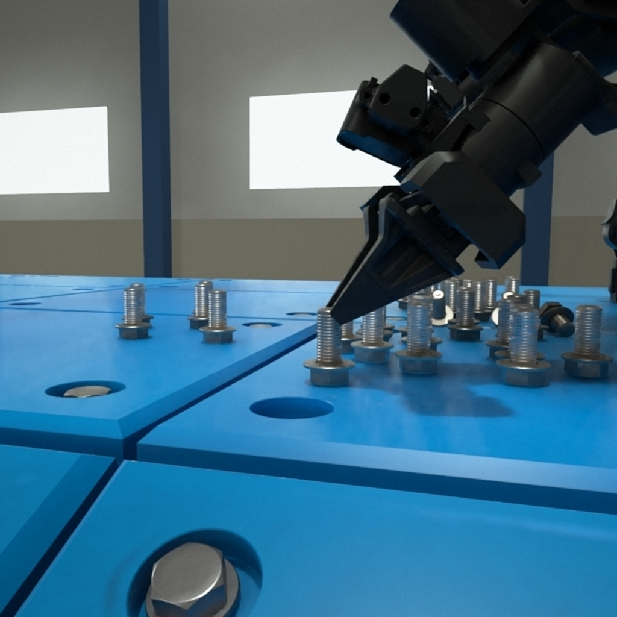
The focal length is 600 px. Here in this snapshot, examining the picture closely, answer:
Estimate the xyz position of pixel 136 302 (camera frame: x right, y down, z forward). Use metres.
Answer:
(-0.158, -0.006, 0.552)

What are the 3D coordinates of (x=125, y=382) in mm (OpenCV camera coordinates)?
(-114, 46, 374)

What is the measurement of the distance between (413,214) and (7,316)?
0.591 meters

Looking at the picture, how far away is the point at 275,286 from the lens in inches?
53.37

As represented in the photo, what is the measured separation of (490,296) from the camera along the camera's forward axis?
759mm

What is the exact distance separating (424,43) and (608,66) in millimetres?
117

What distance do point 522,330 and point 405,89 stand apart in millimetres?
163

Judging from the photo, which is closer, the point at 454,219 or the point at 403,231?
the point at 454,219

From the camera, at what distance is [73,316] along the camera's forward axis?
28.80 inches

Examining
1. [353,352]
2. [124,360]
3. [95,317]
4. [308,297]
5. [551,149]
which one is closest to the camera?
[551,149]

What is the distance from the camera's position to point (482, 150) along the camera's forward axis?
1.131 ft

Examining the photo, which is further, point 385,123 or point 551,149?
point 551,149

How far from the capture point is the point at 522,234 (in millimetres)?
287

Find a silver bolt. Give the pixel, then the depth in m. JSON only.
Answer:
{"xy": [328, 332], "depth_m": 0.370}

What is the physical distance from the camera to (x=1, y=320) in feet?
2.264

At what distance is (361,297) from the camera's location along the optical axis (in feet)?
1.159

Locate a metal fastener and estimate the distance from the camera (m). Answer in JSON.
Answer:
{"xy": [541, 364], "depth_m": 0.378}

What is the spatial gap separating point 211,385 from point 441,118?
8.55 inches

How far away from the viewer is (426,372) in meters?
0.408
